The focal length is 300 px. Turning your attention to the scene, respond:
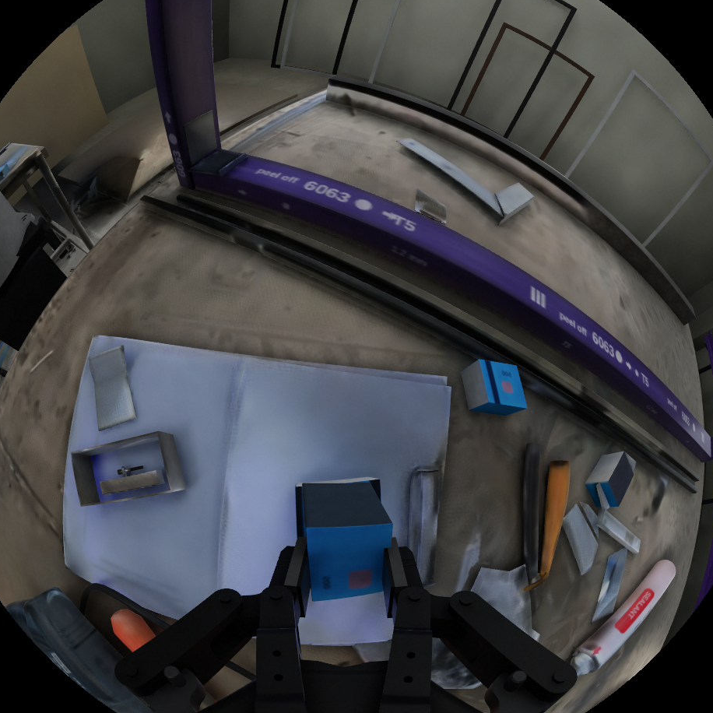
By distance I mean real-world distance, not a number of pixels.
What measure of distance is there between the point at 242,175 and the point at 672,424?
0.715 meters

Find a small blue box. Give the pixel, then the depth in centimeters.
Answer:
(359, 527), 11.2 centimeters

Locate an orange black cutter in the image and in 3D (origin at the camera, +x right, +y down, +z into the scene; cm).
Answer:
[559,474], at (19.1, 11.2, 21.9)

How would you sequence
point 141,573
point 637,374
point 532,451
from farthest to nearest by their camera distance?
point 637,374 > point 532,451 > point 141,573

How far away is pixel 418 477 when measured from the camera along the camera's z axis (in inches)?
8.00

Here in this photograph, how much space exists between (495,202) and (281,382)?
37.0 centimetres

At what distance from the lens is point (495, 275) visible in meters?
0.266

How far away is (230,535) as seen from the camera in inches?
6.46

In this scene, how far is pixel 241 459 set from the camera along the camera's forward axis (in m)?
0.185

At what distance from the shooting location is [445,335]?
253mm

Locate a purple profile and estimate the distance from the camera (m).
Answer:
(437,257), 0.260 m

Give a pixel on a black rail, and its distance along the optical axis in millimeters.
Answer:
[582,399], 270 millimeters

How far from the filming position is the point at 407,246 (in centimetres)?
26.3

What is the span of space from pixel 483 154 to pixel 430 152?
0.154 meters

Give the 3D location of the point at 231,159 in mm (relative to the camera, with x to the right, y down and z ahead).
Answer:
(-139, -219, 260)

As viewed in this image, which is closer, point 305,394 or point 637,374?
point 305,394

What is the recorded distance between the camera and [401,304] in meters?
0.253

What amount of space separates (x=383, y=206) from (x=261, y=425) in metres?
0.231

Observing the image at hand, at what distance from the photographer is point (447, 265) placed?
26.4cm

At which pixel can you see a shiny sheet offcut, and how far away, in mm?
(614, 560), 207 mm

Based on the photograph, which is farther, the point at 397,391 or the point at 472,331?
the point at 472,331

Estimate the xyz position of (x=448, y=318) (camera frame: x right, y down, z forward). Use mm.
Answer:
(86, -35, 265)
